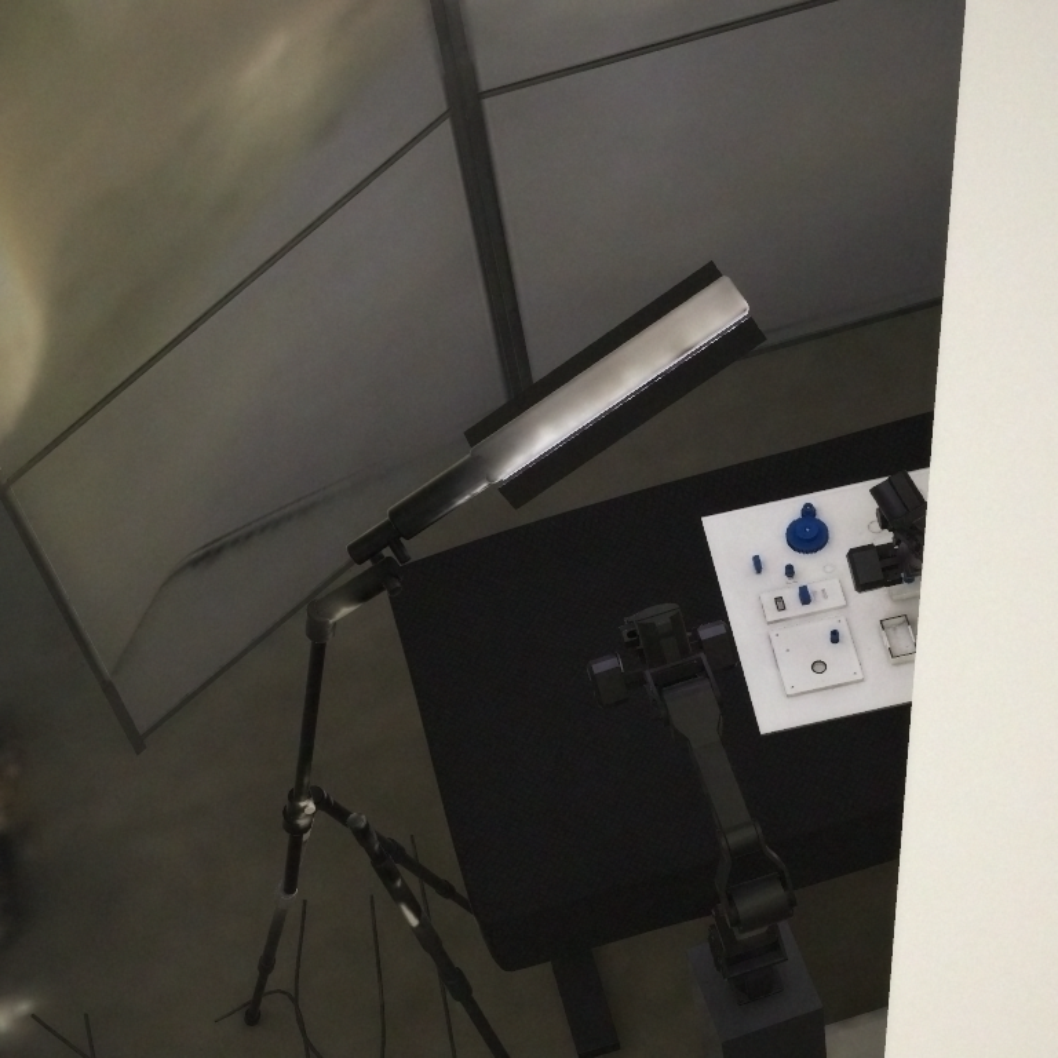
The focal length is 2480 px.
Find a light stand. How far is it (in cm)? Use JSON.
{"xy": [580, 379], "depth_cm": 288.6}
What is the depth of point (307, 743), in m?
3.19
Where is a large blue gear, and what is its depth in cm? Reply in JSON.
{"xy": [795, 537], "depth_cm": 361.3}
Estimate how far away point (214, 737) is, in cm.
444.8
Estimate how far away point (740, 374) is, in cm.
477.9
